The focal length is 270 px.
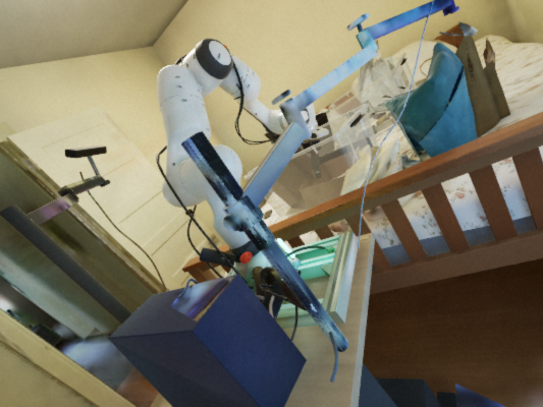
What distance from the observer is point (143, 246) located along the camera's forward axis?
228.3cm

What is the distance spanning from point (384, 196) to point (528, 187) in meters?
0.33

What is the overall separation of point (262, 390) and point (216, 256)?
0.32 m

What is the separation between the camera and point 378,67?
1.52 meters

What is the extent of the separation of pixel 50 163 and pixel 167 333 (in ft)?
6.98

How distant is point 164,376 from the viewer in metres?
0.56

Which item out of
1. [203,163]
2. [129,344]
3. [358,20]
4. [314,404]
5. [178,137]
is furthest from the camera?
[178,137]

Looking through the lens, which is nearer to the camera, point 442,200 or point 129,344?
point 129,344

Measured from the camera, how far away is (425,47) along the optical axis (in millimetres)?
1995

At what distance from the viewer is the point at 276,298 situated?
0.55m

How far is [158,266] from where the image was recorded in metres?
2.32

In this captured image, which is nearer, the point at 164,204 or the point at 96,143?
the point at 96,143

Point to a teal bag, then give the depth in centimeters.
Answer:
[462,86], 77.4 centimeters

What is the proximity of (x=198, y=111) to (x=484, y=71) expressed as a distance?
2.822 ft

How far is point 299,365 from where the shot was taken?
19.99 inches

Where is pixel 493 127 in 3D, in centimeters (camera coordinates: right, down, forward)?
(72.1, -24.6, 83.5)

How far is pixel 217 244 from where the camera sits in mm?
2814

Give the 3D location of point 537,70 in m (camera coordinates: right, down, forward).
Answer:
(1.042, -0.521, 0.997)
